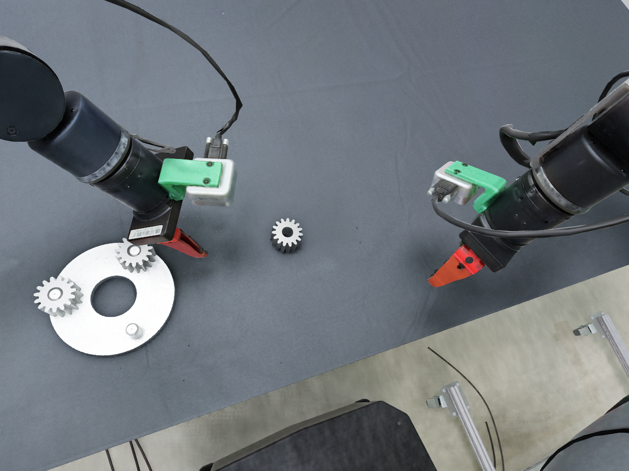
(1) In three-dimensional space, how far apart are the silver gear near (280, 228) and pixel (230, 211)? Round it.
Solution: 8 cm
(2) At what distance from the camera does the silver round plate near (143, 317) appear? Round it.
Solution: 47 cm
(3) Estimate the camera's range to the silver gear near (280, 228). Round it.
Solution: 53 cm
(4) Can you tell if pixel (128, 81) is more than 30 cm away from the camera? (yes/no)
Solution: yes
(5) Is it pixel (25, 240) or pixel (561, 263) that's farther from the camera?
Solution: pixel (561, 263)
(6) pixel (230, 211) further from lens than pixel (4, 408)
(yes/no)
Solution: yes
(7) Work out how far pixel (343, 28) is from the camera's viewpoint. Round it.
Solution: 75 cm
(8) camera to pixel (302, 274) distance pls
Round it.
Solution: 54 cm
